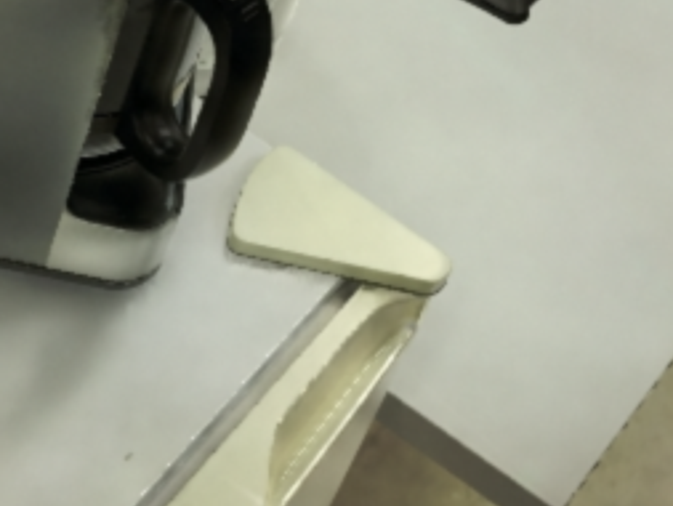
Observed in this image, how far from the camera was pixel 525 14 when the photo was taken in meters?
1.11

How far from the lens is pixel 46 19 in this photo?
45.64 inches

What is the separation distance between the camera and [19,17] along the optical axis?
1158 mm

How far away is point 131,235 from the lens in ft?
4.17

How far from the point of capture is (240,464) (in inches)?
49.86

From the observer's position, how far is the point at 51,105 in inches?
47.30
